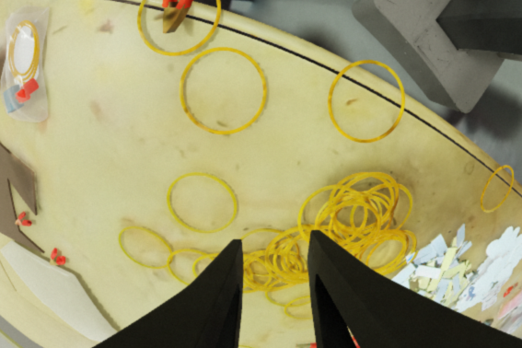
(1) is the clear kit bag at (28, 103) on the gripper's right side
Write 1 for yes and 0 for no.
Solution: 0
(2) left or right of the gripper, the surface at (464, 307)?
Solution: right
(3) How far is the surface at (464, 307) from me, looking through this camera?
Solution: 22.0 cm
